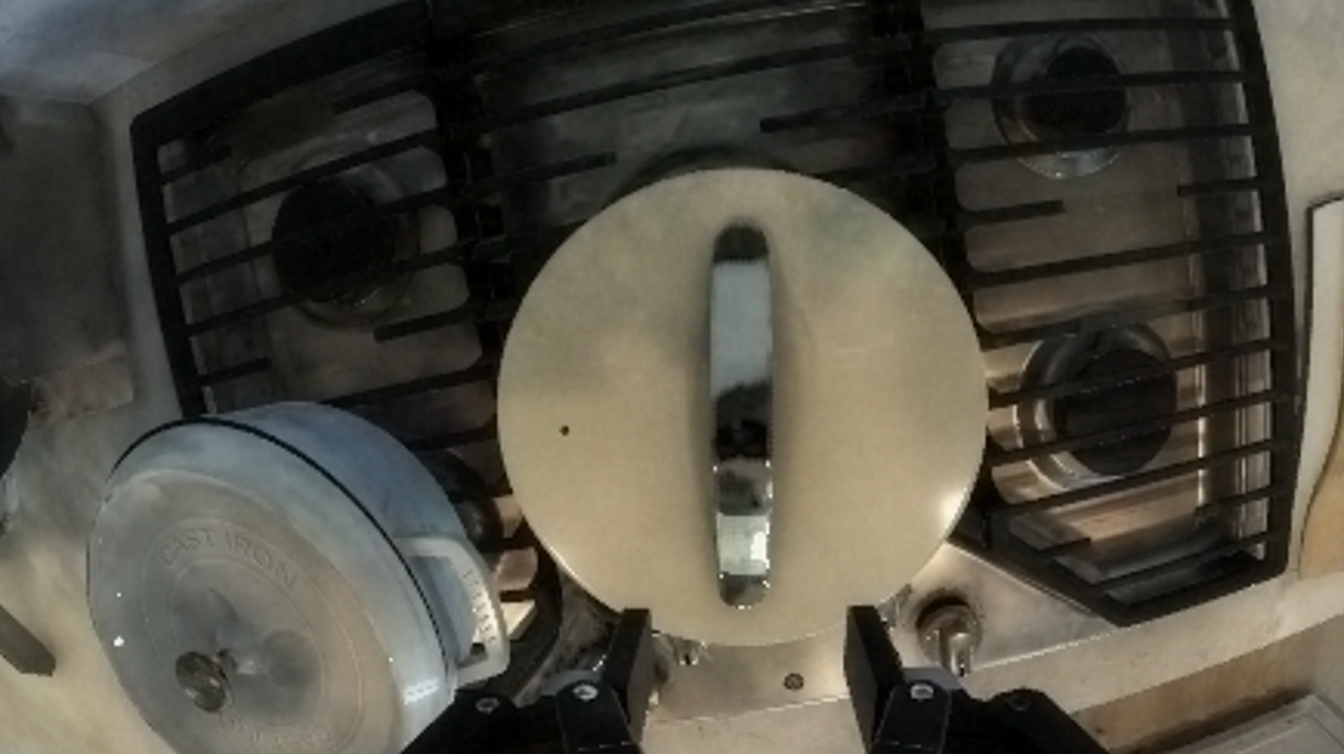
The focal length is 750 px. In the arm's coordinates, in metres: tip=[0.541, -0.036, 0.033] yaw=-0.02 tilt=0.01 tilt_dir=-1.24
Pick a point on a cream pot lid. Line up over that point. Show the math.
Cream pot lid: pixel (733, 461)
Going straight down, the gripper lands at: (744, 506)
Gap right in the picture ≈ -0.003 m
Gap up in the picture ≈ 0.019 m
Picture right, in the arm's axes = (cos(yaw), sin(yaw)) = (cos(-0.02), sin(-0.02)) = (1.000, -0.020)
Picture up, in the arm's axes = (-sin(yaw), cos(yaw)) = (0.020, 1.000)
Move = gap right · picture right + gap up · picture up = -0.003 · (1.000, -0.020) + 0.019 · (0.020, 1.000) = (-0.003, 0.019) m
Goal = tip + move = (0.541, -0.036) + (-0.003, 0.019) = (0.538, -0.017) m
Length of the move = √((-0.003)² + 0.019²) = 0.019 m
Lined up before the move (within 0.02 m)? 0.019 < 0.02, so yes
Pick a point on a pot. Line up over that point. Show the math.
Pot: pixel (372, 474)
Going straight down, the gripper lands at: (744, 506)
Gap right in the picture ≈ -0.189 m
Gap up in the picture ≈ -0.015 m (measured in the arm's xy plane; from this camera angle, the point appears above the landing spot)
Picture right, in the arm's axes = (cos(yaw), sin(yaw)) = (cos(-0.02), sin(-0.02)) = (1.000, -0.020)
Picture up, in the arm's axes = (-sin(yaw), cos(yaw)) = (0.020, 1.000)
Move = gap right · picture right + gap up · picture up = -0.189 · (1.000, -0.020) + (-0.015) · (0.020, 1.000) = (-0.189, -0.011) m
Goal = tip + move = (0.541, -0.036) + (-0.189, -0.011) = (0.352, -0.047) m
Length of the move = √((-0.189)² + (-0.011)²) = 0.189 m
Lined up before the move (within 0.02 m)? 0.189 ≥ 0.02, so no
